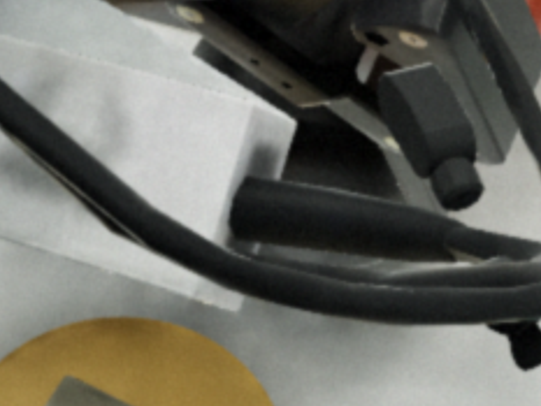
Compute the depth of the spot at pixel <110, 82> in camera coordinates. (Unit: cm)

around 57.5 cm

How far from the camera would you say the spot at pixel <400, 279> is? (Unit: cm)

around 44.6 cm

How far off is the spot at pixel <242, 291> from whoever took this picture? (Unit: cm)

around 41.8 cm

